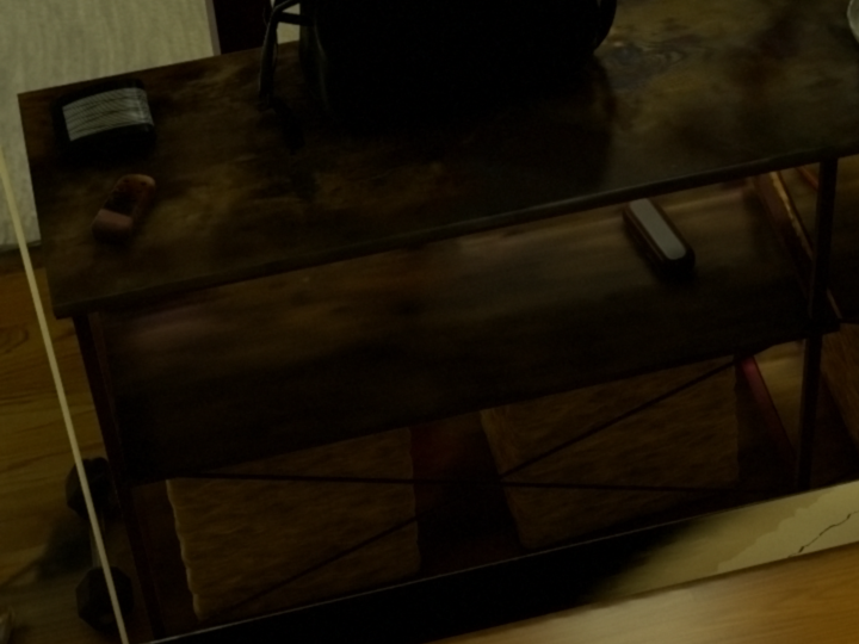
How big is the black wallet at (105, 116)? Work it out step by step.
Physical size ≈ 11.1 cm
Edge pixels: (52, 127), (149, 108)
Apparent size = √((149 - 52)² + (127 - 108)²) = 99 px
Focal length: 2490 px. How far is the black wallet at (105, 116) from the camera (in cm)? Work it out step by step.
Depth = focal length × physical size / apparent size = 2490 × 11.1 / 99 = 279.2 cm
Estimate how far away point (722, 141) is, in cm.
285.4
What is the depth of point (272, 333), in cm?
308.6
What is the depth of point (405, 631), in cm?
324.6
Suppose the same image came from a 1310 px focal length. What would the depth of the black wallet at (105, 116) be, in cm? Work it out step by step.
Depth = focal length × physical size / apparent size = 1310 × 11.1 / 99 = 146.9 cm
